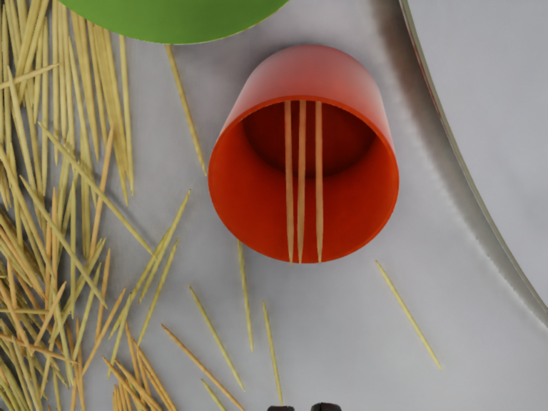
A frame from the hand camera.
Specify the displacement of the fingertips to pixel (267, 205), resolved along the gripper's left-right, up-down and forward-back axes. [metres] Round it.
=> 0.01 left / 0.01 up / 0.07 forward
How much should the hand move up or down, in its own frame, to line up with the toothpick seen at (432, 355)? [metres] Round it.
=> 0.07 down
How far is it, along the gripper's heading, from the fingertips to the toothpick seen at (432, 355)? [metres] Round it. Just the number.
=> 0.09
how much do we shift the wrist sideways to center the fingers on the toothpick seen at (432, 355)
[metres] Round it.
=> 0.05 right
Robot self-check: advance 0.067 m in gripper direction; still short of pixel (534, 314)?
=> Yes.
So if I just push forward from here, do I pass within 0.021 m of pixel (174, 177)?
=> No.
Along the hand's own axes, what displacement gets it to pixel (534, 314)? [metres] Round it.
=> 0.08 right / 0.05 down / 0.09 forward
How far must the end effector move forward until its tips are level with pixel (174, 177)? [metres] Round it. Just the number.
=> 0.09
